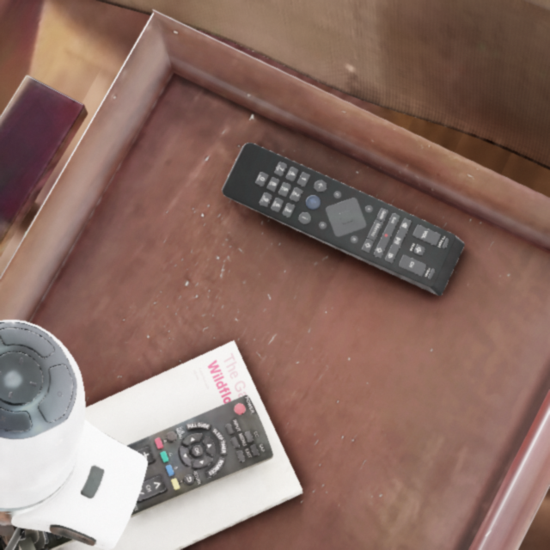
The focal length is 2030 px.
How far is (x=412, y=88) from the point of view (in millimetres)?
2121

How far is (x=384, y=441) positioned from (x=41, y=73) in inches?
36.93

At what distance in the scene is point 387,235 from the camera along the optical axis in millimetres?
1497

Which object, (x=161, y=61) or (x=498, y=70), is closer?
(x=161, y=61)

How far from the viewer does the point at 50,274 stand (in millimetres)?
1514

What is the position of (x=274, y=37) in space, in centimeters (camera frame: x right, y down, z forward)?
(0.0, -25.3, 215.6)

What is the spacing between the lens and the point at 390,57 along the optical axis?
2.054m

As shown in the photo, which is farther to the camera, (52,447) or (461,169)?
(461,169)

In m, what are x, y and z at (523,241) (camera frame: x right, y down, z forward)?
(0.185, -0.025, 1.509)

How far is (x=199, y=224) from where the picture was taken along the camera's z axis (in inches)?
60.24

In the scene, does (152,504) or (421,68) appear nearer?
(152,504)

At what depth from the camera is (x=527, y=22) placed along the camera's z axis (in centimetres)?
182.1

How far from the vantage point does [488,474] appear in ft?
4.809

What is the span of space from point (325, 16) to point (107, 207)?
21.91 inches

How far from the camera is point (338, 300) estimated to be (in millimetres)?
1508

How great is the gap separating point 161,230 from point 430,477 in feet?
0.902

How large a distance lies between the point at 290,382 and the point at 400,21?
56.8 cm
